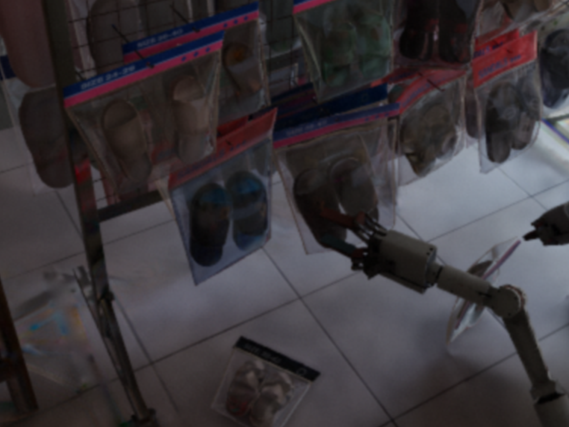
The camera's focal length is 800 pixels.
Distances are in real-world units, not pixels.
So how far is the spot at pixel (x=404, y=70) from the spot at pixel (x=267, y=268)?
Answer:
about 0.69 m
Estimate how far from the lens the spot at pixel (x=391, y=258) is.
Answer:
about 1.27 m
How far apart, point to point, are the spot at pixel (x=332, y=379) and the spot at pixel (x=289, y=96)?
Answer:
about 0.68 m
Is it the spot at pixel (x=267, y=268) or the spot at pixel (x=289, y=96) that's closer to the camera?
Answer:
the spot at pixel (x=289, y=96)
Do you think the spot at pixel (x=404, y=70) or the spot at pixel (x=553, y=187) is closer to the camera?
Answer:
the spot at pixel (x=404, y=70)
